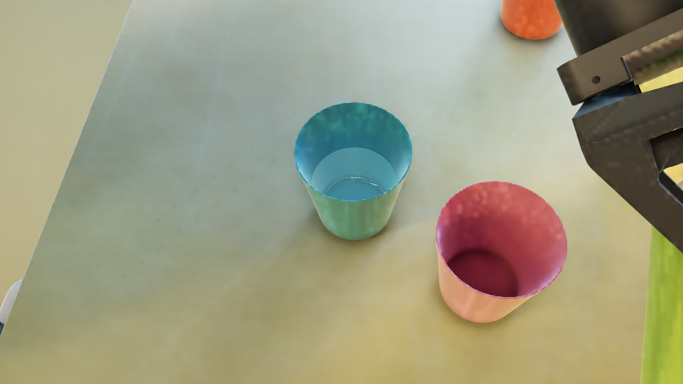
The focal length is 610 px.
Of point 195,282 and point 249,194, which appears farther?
point 249,194

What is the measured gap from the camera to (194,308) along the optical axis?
42.6 centimetres

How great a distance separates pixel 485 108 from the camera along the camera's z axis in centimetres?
50.2

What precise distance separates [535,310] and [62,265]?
33.9cm

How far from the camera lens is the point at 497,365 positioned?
40.0 centimetres

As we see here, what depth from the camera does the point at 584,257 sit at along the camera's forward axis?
435 mm

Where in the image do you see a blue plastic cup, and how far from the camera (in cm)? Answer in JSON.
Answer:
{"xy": [360, 139], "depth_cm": 43.4}

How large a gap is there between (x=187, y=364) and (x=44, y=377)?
95mm

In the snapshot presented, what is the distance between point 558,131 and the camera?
1.604 ft

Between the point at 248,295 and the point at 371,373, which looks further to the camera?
the point at 248,295

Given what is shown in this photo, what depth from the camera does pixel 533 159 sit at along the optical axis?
47.7cm

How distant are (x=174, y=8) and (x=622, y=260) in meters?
0.440

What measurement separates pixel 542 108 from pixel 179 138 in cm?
29.9

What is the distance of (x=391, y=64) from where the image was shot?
1.734 feet

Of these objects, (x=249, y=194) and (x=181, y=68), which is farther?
(x=181, y=68)

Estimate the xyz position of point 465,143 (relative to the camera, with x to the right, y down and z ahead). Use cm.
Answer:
(9.9, -3.9, 48.6)

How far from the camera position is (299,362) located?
406 millimetres

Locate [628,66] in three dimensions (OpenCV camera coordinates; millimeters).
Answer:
(99, -43, 210)
